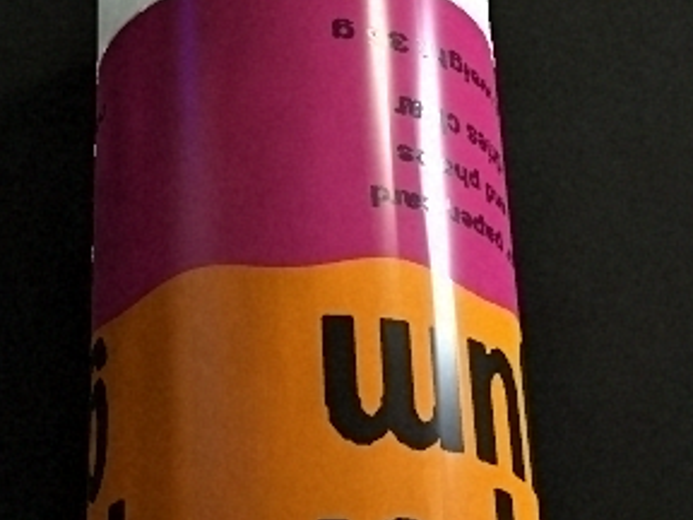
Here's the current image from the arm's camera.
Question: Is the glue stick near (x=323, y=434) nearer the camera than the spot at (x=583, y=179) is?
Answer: Yes

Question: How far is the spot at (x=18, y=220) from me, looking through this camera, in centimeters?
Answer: Around 13.9 cm

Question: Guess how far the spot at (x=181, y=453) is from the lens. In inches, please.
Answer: Around 4.0 in

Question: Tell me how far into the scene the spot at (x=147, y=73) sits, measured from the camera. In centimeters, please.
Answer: Around 11.6 cm

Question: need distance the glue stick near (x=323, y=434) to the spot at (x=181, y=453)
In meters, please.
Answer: Around 0.009 m

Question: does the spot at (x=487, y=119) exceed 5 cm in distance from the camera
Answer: Yes

